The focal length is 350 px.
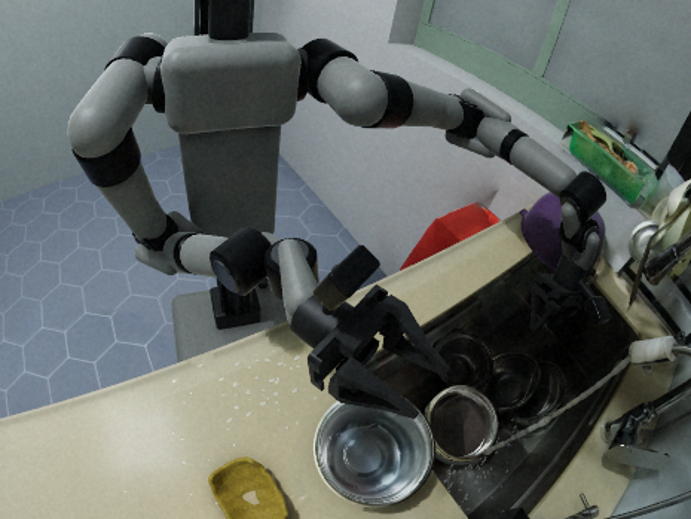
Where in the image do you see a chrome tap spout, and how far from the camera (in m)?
[653,272], 0.454 m

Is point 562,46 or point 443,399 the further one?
point 562,46

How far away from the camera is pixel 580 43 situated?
71.6cm

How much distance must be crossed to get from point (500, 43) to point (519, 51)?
77 mm

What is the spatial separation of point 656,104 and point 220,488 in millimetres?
1213

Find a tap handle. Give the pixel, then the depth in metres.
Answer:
(621, 448), 0.362 metres

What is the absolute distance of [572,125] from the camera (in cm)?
72.8

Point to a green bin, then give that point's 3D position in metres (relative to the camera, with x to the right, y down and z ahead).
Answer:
[617, 174], at (0.672, -0.189, 0.664)

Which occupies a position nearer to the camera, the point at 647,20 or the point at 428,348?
the point at 428,348

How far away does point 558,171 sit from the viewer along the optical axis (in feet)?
1.552

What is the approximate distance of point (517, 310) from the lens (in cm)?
91.1

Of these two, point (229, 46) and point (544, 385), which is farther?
point (544, 385)

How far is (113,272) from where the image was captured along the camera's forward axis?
137.5 centimetres

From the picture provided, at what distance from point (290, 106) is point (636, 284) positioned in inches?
27.75

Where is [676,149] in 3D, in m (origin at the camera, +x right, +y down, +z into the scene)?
(0.899, -0.263, 0.610)

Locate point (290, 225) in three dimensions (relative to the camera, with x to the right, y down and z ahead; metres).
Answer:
(-0.284, -0.176, 1.788)

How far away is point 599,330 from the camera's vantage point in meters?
0.734

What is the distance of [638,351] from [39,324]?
6.049 feet

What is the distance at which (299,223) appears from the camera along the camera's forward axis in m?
1.807

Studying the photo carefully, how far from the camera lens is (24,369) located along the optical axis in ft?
3.152
